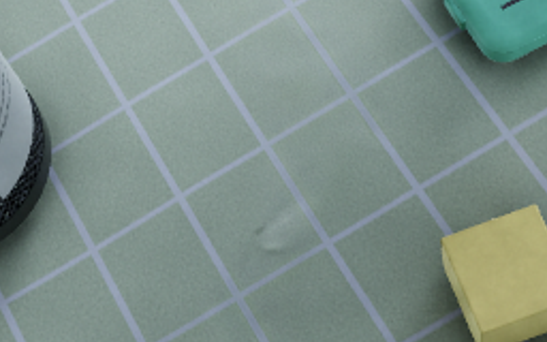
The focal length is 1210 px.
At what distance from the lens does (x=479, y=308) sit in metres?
0.40

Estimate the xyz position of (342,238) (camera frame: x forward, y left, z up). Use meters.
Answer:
(0.448, -0.025, -0.025)

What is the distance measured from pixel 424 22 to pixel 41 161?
0.16 meters

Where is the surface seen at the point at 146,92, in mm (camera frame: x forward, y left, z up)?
(483, 51, 31)

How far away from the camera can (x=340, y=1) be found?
1.593 ft

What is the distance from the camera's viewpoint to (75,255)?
0.46 meters

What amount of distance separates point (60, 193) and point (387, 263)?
0.13 meters

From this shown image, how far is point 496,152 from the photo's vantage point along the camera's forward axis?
0.45 metres

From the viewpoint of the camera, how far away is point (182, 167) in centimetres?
46.8

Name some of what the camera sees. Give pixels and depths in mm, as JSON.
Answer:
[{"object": "yellow block", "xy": [509, 261], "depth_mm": 399}]

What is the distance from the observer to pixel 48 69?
495mm

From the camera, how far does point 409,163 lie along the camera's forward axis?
45.5 centimetres

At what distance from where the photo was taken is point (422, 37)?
0.47 meters
